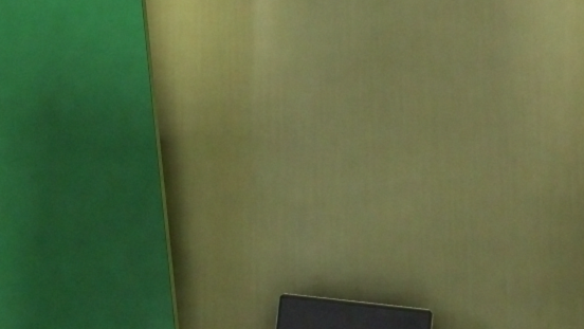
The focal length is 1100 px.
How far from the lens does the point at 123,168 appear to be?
0.749 ft

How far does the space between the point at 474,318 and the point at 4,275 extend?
0.317 ft

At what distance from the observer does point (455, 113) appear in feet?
0.746

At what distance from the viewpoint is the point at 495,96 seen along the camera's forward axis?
0.227m

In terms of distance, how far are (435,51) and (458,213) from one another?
0.034 metres

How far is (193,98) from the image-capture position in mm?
233

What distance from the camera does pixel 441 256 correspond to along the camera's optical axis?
0.734 feet

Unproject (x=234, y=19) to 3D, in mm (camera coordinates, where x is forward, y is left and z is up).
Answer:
(235, 12, 31)

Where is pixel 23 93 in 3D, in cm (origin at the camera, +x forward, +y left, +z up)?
(23.3, 5.6, 1.5)

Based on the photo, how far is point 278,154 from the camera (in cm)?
23.0

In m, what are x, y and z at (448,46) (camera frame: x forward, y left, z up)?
(0.230, -0.033, 0.025)

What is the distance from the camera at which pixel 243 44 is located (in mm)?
234

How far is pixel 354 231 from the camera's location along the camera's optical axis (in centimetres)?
22.6

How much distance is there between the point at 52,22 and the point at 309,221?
68 millimetres

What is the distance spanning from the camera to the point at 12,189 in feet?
0.755
